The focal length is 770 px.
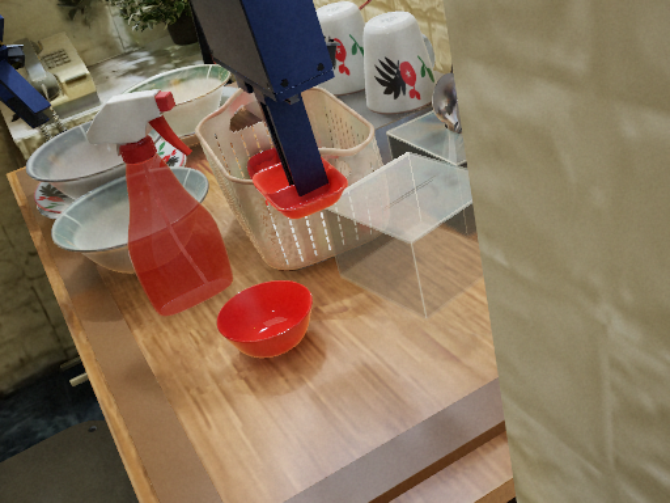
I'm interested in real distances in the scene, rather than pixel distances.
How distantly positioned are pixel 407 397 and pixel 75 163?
618mm

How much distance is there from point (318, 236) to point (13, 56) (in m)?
0.551

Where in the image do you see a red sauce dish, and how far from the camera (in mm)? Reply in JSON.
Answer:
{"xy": [282, 199], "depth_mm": 612}

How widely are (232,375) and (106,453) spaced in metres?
0.532

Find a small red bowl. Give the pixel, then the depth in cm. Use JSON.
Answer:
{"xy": [274, 320], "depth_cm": 70.6}

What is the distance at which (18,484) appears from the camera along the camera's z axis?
3.577 ft

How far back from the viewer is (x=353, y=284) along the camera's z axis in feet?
2.424

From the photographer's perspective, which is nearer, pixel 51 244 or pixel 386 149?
pixel 386 149

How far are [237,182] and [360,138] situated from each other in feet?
0.524

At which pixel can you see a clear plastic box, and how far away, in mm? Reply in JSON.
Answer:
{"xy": [452, 245], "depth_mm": 657}

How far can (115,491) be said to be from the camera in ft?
3.395

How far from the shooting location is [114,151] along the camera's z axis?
102.5 cm

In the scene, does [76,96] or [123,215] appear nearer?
[123,215]

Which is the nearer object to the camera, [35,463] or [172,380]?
[172,380]

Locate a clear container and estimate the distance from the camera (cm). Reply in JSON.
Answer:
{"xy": [403, 212], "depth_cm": 66.5}

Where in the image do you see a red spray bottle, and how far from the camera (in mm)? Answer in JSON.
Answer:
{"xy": [161, 235], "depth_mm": 717}

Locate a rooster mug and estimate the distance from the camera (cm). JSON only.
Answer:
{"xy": [390, 62], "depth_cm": 81.4}

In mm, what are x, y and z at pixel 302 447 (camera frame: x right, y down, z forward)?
(-24, 147, 574)

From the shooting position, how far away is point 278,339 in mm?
638

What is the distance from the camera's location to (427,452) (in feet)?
1.736

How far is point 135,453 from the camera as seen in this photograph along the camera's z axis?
60.9 centimetres

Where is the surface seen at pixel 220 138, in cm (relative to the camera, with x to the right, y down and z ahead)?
(-13.4, -13.3, 89.8)

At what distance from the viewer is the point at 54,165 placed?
98.1 centimetres
